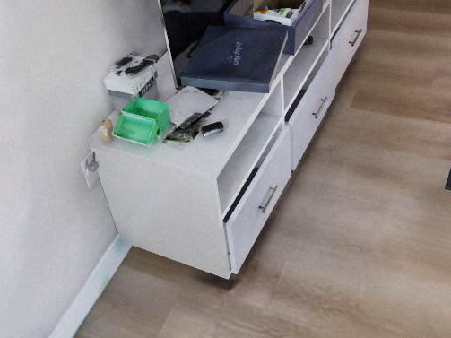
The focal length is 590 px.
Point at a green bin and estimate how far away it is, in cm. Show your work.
Location: (138, 122)
Opposite edges: (119, 114), (169, 128)
Span in pixels = √((169 - 119)² + (128 - 114)²) = 52 px
Real span ≈ 16.4 cm
Depth = focal length × real span / span in pixels = 590 × 16.4 / 52 = 186.1 cm
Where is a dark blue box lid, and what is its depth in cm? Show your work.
Location: (247, 56)
Opposite edges: (192, 54), (278, 61)
Span in pixels = √((278 - 192)² + (61 - 54)²) = 86 px
Real span ≈ 27.5 cm
Depth = focal length × real span / span in pixels = 590 × 27.5 / 86 = 188.7 cm
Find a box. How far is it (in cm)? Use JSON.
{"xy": [143, 82], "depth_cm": 189.3}
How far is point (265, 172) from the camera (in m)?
2.029
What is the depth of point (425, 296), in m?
1.950
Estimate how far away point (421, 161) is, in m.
2.393
